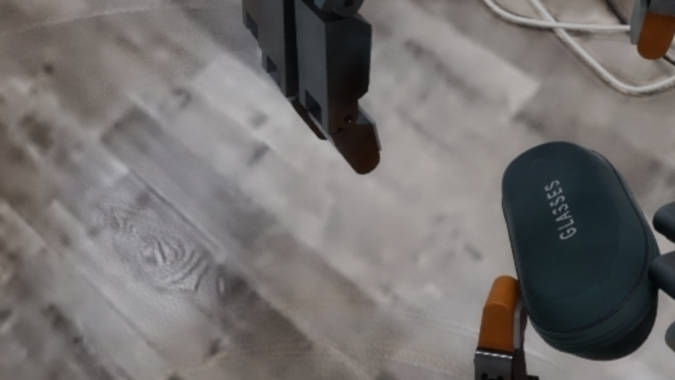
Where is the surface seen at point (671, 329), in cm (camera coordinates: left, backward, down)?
(-14.2, -38.2, 5.9)

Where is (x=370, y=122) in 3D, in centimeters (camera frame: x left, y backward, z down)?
(-1.7, -46.6, -3.4)

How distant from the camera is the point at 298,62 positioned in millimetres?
459

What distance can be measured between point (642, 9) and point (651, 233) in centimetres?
11.2

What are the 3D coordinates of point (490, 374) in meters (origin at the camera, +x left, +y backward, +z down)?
(-0.081, -0.483, 0.097)

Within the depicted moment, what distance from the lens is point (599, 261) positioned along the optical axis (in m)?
0.421

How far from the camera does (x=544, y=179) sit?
1.660ft

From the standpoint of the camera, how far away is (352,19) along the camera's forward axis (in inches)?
16.50

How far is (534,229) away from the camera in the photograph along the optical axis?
47.2cm

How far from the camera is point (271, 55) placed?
483 mm

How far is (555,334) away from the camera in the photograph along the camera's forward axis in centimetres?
42.6

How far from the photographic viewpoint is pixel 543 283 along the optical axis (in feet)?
1.415

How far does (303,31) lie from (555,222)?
158mm

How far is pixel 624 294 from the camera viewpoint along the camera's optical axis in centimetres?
41.3
